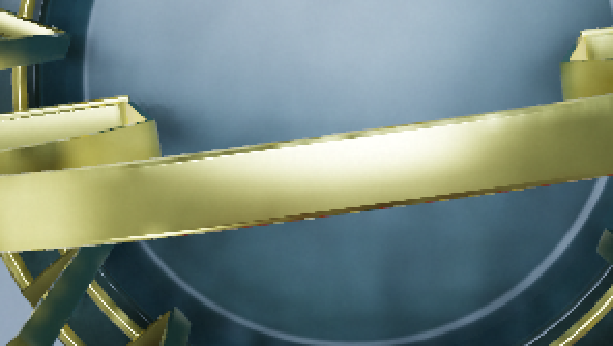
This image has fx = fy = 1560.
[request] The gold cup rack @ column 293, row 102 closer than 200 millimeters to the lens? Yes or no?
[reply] No.
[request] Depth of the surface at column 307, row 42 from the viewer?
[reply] 389 millimeters.
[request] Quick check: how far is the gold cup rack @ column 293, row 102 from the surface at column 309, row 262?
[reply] 41 millimeters.
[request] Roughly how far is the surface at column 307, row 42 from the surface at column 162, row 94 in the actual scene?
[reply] 38 millimeters.
